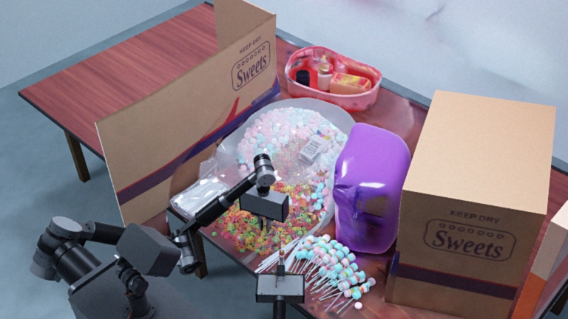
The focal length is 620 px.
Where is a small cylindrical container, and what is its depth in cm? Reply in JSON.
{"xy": [322, 85], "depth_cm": 293.4}
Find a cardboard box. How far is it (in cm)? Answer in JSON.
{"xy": [484, 162], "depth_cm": 179.4}
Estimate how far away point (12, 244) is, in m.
3.121
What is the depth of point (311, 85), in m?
2.985
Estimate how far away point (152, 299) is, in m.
1.382
